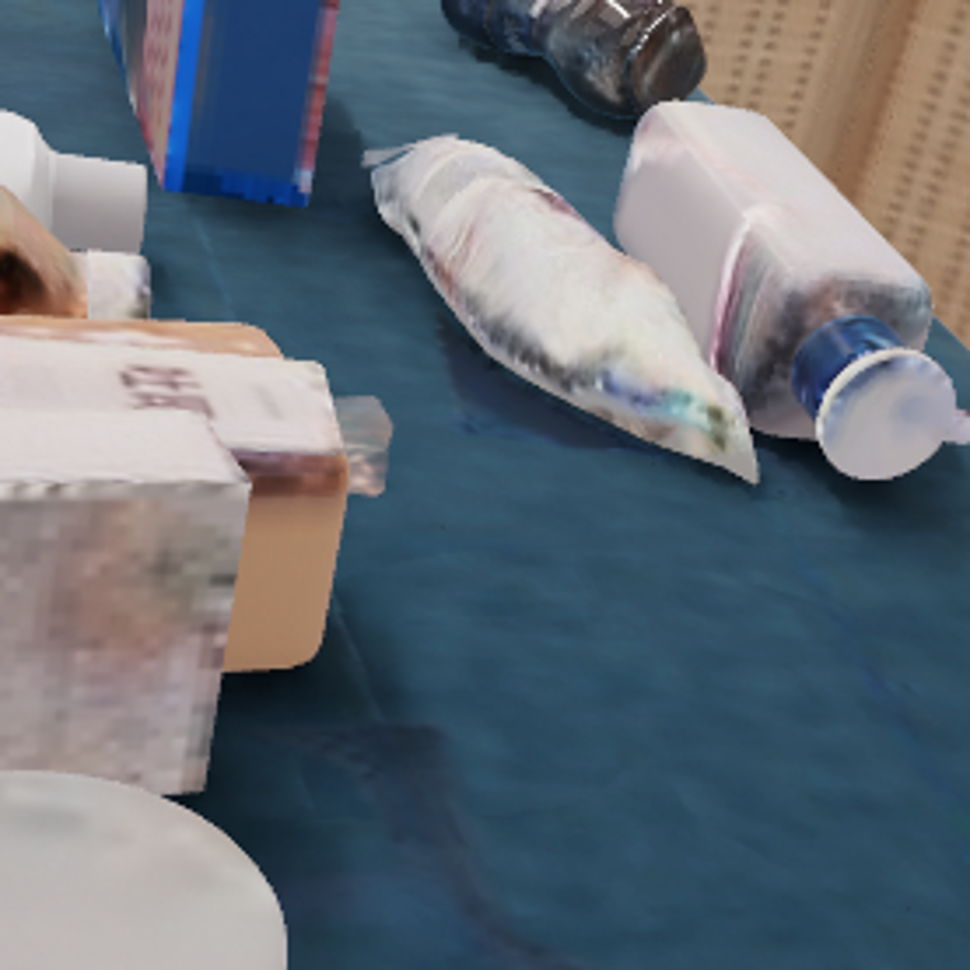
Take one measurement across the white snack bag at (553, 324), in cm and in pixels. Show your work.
Physical span ≈ 4.8 cm
Edge pixels: (514, 373), (614, 249)
Apparent span = √((614 − 514)² + (373 − 249)²) = 159 px
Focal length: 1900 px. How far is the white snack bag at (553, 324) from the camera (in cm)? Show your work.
Distance = focal length × physical span ÷ apparent span = 1900 × 4.8 ÷ 159 = 57.4 cm
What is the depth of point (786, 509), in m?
0.555
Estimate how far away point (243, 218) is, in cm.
65.4
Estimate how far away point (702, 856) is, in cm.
40.7
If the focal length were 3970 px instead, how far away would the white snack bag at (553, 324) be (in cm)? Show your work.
Distance = focal length × physical span ÷ apparent span = 3970 × 4.8 ÷ 159 = 119.8 cm
